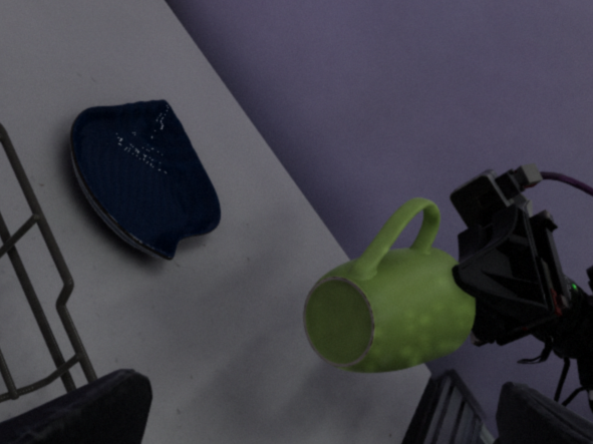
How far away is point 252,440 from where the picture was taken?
536mm

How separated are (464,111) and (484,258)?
43.5cm

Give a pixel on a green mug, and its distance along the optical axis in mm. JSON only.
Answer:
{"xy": [388, 334], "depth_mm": 355}

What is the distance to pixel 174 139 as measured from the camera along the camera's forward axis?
0.677m

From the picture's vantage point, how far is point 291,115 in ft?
3.055

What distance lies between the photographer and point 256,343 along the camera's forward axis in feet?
2.026

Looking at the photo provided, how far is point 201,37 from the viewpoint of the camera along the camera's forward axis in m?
0.958

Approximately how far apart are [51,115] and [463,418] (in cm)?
67.2

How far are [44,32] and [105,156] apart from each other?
0.158 meters

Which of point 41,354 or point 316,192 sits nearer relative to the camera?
point 41,354

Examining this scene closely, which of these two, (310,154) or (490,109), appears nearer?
(490,109)

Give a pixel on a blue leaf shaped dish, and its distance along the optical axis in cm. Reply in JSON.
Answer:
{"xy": [123, 150], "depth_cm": 62.7}

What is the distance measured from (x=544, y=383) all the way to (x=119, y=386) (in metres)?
0.873

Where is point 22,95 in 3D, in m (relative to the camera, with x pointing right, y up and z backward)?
(-0.243, 0.112, -0.573)

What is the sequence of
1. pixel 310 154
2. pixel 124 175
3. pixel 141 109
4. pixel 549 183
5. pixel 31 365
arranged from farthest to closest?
pixel 310 154, pixel 549 183, pixel 141 109, pixel 124 175, pixel 31 365

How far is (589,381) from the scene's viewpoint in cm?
49.7

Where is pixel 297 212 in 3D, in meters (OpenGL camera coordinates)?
(0.002, 0.012, -0.843)

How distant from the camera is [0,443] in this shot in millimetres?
96

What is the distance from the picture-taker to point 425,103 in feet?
2.784
